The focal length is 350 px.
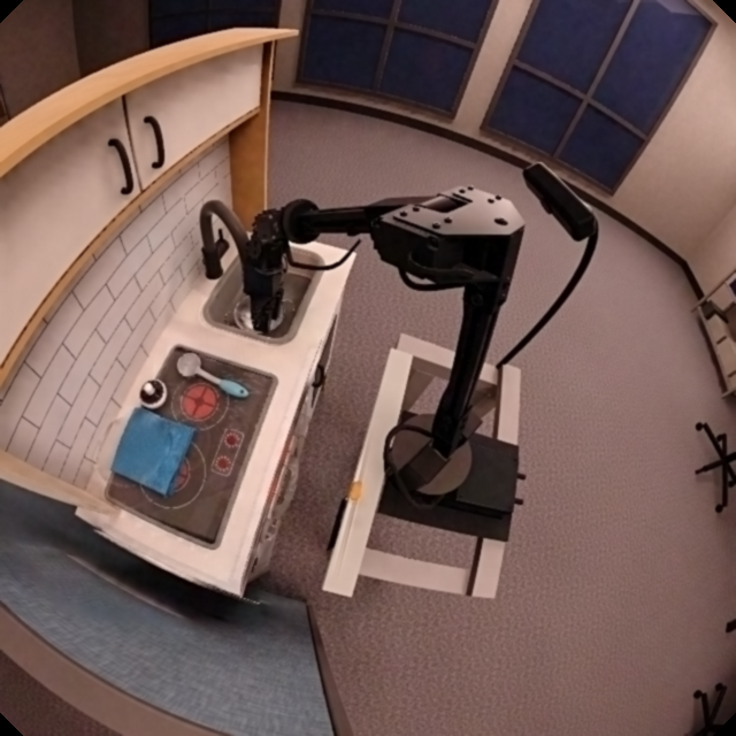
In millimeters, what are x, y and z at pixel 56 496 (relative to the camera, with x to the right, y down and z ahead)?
(-326, 134, 243)

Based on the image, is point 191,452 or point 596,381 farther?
point 596,381

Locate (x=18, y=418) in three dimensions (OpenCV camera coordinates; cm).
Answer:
(-37.7, 5.4, 23.7)

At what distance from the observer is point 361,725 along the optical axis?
677 mm

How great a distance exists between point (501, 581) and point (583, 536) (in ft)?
1.452

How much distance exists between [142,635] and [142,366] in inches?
16.02

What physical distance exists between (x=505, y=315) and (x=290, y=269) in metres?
1.255

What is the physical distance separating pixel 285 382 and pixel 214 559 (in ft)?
0.942

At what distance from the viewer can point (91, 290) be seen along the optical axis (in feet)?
1.060

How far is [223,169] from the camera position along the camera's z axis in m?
0.535

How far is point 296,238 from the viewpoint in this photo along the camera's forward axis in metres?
0.343

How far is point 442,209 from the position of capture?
0.694ft

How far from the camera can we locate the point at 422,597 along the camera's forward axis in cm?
94.2

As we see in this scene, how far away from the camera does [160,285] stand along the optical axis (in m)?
0.482

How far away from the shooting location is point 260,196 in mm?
604

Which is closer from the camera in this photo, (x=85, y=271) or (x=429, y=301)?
(x=85, y=271)

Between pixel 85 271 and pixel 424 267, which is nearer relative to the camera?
pixel 424 267
